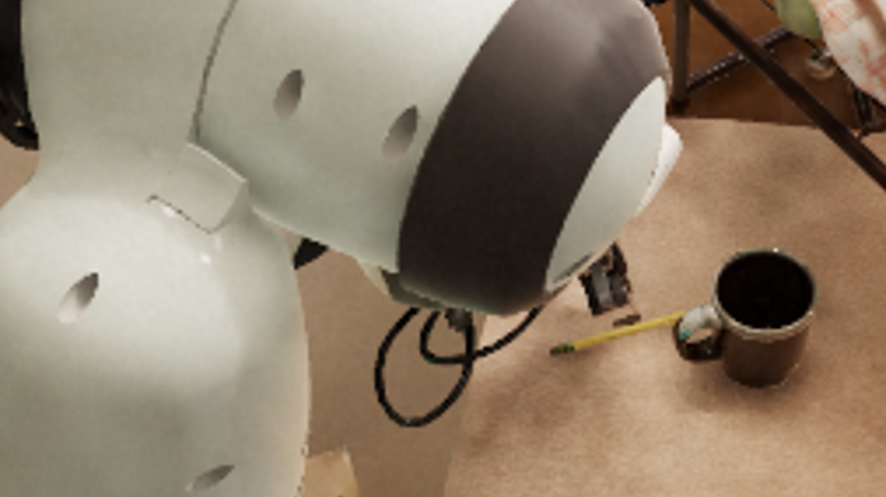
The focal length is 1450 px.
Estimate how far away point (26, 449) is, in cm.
39.4
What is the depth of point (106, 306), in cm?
37.6
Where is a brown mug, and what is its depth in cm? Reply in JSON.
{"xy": [761, 309], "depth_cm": 108.9}
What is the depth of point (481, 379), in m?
1.105
